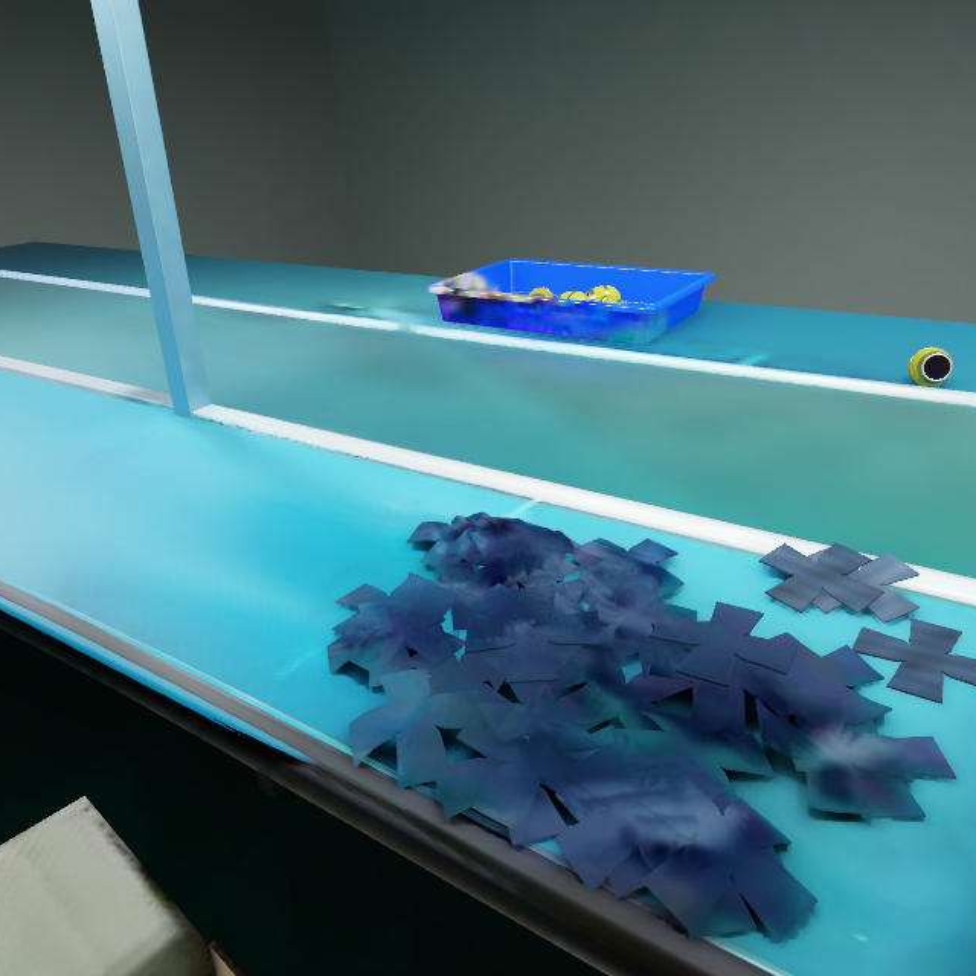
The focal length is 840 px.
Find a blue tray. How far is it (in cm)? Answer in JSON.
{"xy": [651, 307], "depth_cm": 140.2}
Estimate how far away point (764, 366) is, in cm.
130.8
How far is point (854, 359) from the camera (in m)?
1.320
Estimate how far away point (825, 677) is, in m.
0.615
